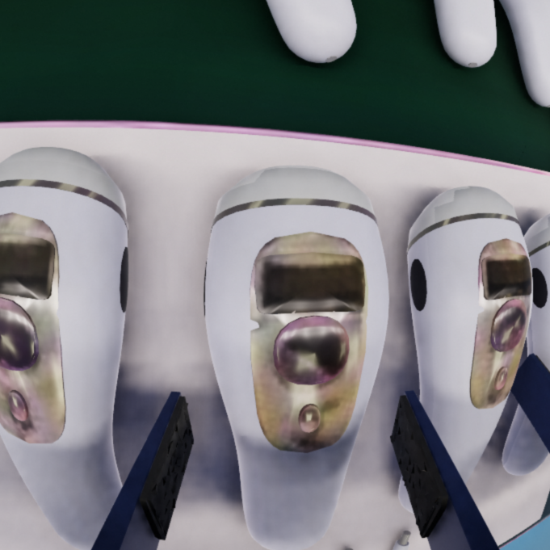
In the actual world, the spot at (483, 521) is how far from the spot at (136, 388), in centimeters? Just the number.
14.7
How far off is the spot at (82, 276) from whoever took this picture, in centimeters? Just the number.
10.2
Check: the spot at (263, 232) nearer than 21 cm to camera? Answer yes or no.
Yes.
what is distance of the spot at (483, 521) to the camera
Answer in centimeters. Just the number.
7.1
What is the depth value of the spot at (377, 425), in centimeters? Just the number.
18.9
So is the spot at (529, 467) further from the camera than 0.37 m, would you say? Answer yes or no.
No.
